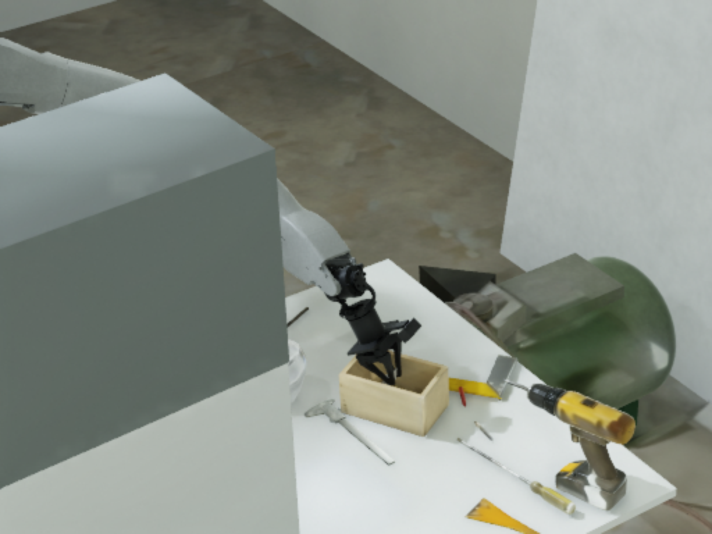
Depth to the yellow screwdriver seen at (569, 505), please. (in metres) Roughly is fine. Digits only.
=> 2.9
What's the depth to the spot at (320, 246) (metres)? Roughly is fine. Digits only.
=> 3.1
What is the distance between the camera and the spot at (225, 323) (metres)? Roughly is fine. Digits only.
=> 2.4
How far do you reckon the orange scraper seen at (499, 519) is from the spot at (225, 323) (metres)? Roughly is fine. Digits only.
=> 0.8
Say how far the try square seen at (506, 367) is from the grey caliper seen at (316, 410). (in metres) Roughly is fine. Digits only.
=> 0.4
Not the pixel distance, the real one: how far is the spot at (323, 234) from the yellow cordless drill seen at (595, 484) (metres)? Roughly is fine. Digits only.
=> 0.7
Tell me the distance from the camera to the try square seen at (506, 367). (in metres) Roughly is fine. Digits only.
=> 3.3
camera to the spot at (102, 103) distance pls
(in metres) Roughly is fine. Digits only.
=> 2.4
